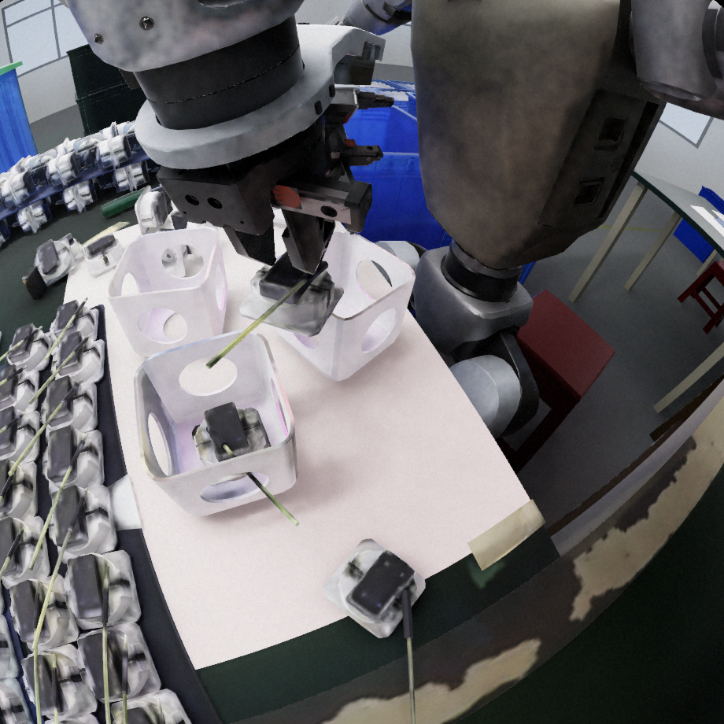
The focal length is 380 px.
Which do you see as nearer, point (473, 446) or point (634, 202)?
point (473, 446)

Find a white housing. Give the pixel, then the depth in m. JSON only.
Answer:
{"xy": [149, 315], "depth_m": 0.308}

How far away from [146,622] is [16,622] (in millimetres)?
100

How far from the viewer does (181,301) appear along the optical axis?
0.239 meters

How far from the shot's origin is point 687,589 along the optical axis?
20.7 centimetres

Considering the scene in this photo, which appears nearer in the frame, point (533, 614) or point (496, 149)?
point (533, 614)

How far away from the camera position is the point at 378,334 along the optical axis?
32.4 cm

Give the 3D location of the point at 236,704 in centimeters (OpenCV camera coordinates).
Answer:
(-7.4, 19.5, 14.4)

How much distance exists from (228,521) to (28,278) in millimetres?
355

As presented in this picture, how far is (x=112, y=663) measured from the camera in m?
0.124

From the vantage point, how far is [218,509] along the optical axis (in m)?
0.204

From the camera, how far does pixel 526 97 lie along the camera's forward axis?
0.180 meters

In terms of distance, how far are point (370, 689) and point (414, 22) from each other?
0.478m

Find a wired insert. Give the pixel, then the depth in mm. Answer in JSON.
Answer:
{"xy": [83, 521], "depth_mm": 175}

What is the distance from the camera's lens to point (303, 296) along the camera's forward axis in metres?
0.202

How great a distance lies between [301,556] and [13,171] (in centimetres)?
71.2

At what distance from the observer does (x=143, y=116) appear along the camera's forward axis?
9.3cm

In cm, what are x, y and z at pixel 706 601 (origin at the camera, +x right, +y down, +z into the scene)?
(33.6, 21.1, 19.8)

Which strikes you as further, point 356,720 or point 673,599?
point 673,599
